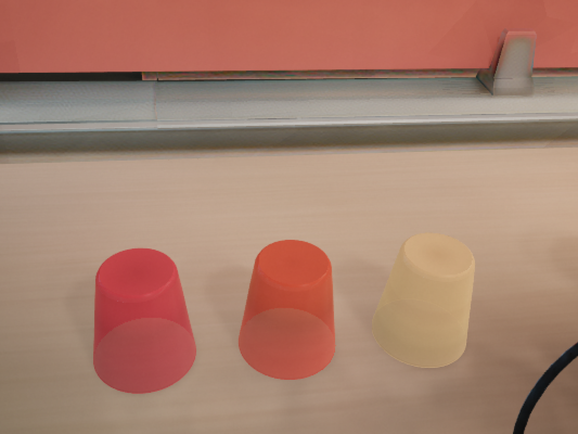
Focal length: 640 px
Question: Pick the farther one: point (514, 25) or the orange-red plastic cup seen at (272, 335).
Answer: Point (514, 25)

Question: Distance from the orange-red plastic cup seen at (272, 335) to the pinkish-red plastic cup seen at (137, 314)? (Unit: mm)
Answer: ~98mm

Question: I need to know which is nearer the camera, point (120, 119) or the pinkish-red plastic cup seen at (137, 314).
Answer: The pinkish-red plastic cup seen at (137, 314)

Question: What's the distance to point (303, 61) from the camera position? (Unit: mm)
Answer: ~761mm

Question: Is the yellow plastic cup seen at (438, 280) less than 700mm out from the lens? (yes/no)
Answer: Yes

Question: Judge whether point (540, 424) lies more than 200mm away from the camera. (yes/no)
Answer: Yes

